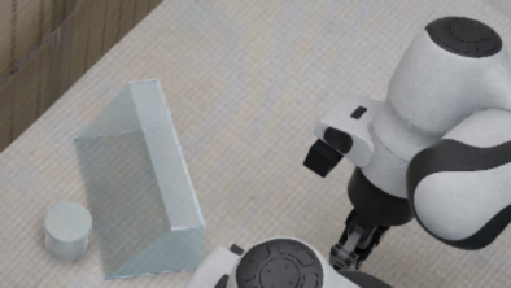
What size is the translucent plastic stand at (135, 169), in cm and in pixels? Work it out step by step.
Physical span ≈ 20.6 cm
Edge pixels: (119, 93), (159, 273)
Span in the image = √((159 - 119)² + (273 - 93)²) = 184 px
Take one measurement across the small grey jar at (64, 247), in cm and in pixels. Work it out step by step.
Physical span ≈ 4.3 cm
Edge pixels: (45, 245), (85, 250)
Span in the image = √((85 - 45)² + (250 - 245)²) = 40 px
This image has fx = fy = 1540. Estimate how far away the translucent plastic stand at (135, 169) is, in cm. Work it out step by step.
Distance = focal length · physical span / span in the image = 1540 · 20.6 / 184 = 172.4 cm
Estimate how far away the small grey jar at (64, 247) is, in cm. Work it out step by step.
Distance = focal length · physical span / span in the image = 1540 · 4.3 / 40 = 165.6 cm
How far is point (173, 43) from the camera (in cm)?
188.1
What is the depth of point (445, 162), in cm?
131.6
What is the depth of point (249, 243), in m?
1.749
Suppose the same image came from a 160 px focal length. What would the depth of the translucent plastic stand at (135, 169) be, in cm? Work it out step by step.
Distance = focal length · physical span / span in the image = 160 · 20.6 / 184 = 17.9 cm
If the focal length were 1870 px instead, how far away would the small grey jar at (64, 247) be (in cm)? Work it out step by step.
Distance = focal length · physical span / span in the image = 1870 · 4.3 / 40 = 201.0 cm
